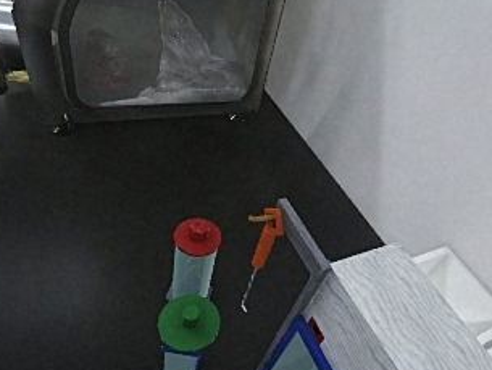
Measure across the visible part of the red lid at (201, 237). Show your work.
Actual span ≈ 5.6 cm
Endpoints: (174, 237), (220, 237)
Span in the image = 220 − 174 = 46 px
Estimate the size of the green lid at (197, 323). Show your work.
Actual span ≈ 6.7 cm
Endpoints: (158, 323), (220, 323)
Span in the image = 220 − 158 = 62 px
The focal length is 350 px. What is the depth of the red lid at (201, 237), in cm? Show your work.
Depth = focal length × actual span ÷ span in the image = 350 × 5.6 ÷ 46 = 42.6 cm
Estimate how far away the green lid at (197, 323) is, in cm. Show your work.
Depth = focal length × actual span ÷ span in the image = 350 × 6.7 ÷ 62 = 37.8 cm
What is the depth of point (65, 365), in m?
0.43
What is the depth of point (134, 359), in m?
0.46
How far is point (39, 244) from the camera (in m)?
0.53
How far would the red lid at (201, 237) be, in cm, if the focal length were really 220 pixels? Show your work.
Depth = focal length × actual span ÷ span in the image = 220 × 5.6 ÷ 46 = 26.8 cm
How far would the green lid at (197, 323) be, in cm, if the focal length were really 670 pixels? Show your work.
Depth = focal length × actual span ÷ span in the image = 670 × 6.7 ÷ 62 = 72.4 cm
